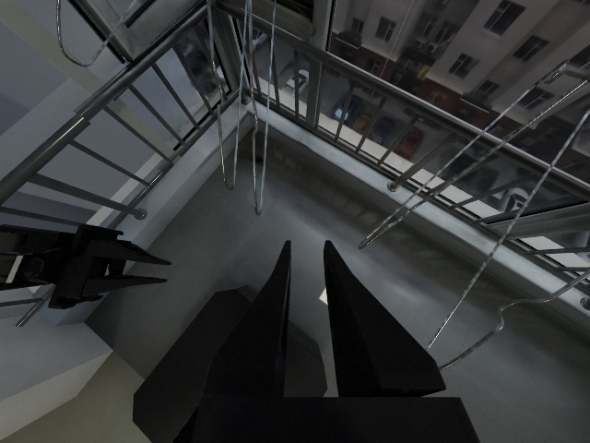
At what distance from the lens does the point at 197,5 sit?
0.732 meters

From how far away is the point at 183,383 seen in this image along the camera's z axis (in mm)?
756

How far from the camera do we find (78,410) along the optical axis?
937mm

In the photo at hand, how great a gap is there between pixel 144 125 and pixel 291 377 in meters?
1.268

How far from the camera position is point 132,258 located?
252 millimetres

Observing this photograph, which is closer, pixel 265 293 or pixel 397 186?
pixel 265 293

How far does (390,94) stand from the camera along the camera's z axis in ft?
2.120

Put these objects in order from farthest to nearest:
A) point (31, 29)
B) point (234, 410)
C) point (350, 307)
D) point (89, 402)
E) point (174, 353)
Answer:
1. point (89, 402)
2. point (174, 353)
3. point (31, 29)
4. point (350, 307)
5. point (234, 410)

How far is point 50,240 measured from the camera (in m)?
0.231

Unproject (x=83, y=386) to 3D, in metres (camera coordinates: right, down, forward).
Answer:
(-1.075, 0.836, 0.955)

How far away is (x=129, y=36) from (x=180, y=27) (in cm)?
22.1

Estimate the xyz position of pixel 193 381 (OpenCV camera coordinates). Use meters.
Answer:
(-0.410, 0.644, 0.757)

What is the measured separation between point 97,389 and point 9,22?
1.468 meters

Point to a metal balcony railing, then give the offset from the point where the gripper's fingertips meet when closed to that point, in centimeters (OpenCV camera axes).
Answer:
(441, 117), offset (46.9, -35.5, 48.9)

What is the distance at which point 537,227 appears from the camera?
2.510 ft

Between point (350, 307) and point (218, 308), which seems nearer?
point (350, 307)

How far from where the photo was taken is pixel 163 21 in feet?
2.112

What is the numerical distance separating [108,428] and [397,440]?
5.248ft

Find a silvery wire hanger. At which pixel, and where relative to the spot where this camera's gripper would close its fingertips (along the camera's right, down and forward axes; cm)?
(59,32), offset (-27.4, -22.9, 8.7)
